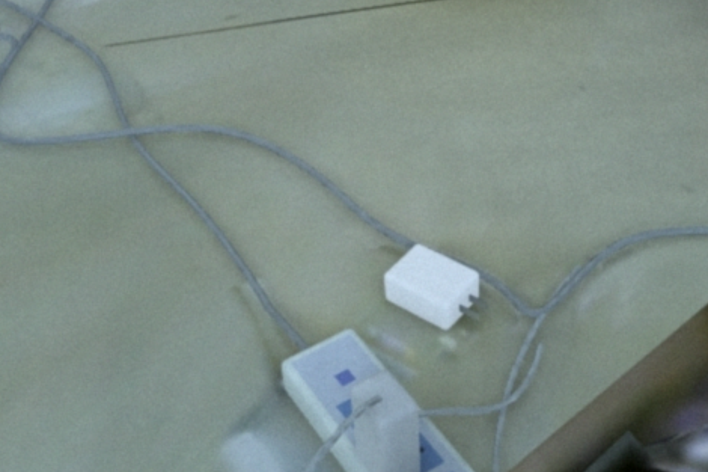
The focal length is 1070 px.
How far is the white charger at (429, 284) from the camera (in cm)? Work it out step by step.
Actual size ≈ 6.1 cm
Endpoints: (393, 266), (471, 306)
Apparent size = sqrt((471 - 393)^2 + (306 - 266)^2) = 88 px
Distance from the camera = focal length * actual size / apparent size = 1070 * 6.1 / 88 = 74.2 cm
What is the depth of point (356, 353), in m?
0.696
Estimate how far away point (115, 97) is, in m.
0.977
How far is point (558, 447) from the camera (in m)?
0.308
